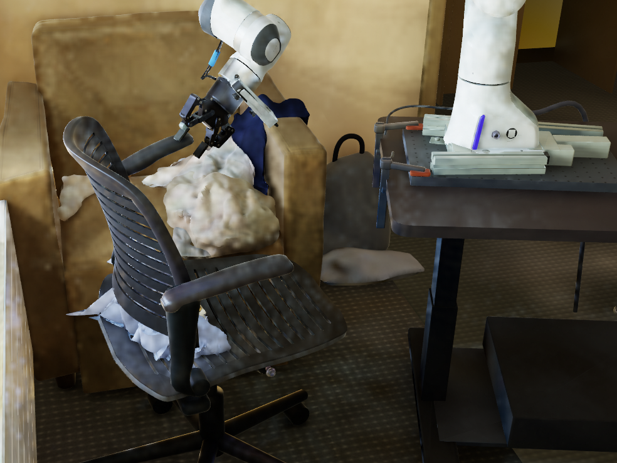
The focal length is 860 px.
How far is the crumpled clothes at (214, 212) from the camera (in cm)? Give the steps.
Physical span ≈ 28.3 cm
Edge pixels: (167, 220), (275, 202)
Span in pixels = √((275 - 167)² + (220 - 202)²) = 109 px
Distance = focal length · physical span / span in pixels = 860 · 28.3 / 109 = 223.3 cm
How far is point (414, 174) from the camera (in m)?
1.769
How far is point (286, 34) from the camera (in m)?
1.924
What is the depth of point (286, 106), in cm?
238.5
